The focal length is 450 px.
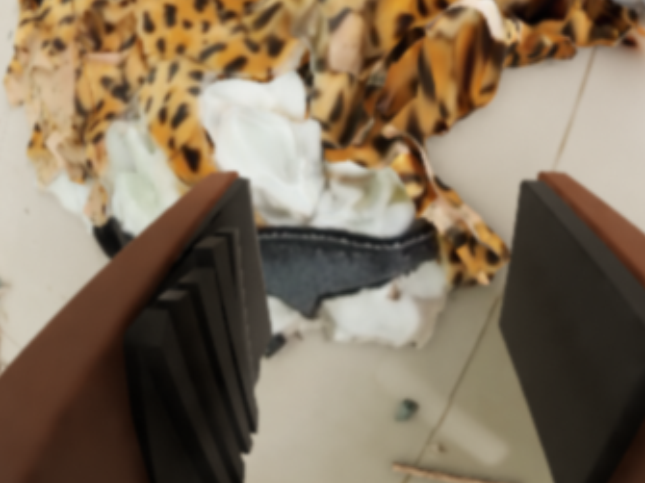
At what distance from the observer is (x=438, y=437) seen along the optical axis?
342 millimetres

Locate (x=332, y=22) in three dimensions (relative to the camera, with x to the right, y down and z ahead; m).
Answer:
(0.004, -0.140, 0.267)

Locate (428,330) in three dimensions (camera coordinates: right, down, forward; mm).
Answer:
(77, 65, 319)

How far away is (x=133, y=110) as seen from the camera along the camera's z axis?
33.5 cm

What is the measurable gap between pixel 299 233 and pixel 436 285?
0.106 meters

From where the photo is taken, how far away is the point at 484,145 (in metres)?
0.312

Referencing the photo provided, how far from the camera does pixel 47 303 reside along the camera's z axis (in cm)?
47.5

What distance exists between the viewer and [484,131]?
31.1 centimetres

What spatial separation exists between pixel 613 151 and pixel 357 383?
274 mm

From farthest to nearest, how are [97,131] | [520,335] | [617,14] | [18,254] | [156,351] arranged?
[18,254] > [97,131] > [617,14] > [520,335] > [156,351]

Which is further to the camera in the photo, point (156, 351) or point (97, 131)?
point (97, 131)

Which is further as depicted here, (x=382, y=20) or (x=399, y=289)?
(x=399, y=289)

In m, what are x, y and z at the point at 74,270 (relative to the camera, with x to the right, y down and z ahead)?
(-0.277, 0.031, 0.452)

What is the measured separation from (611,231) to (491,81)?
0.285m

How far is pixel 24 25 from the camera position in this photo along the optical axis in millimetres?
286

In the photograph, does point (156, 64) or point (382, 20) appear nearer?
point (382, 20)

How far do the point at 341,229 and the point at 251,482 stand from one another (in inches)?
11.28

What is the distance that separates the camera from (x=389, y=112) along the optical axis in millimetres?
295

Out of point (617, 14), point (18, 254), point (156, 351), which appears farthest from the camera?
point (18, 254)

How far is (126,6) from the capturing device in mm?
304

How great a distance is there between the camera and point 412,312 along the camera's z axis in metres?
0.325

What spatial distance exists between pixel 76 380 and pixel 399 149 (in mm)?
274
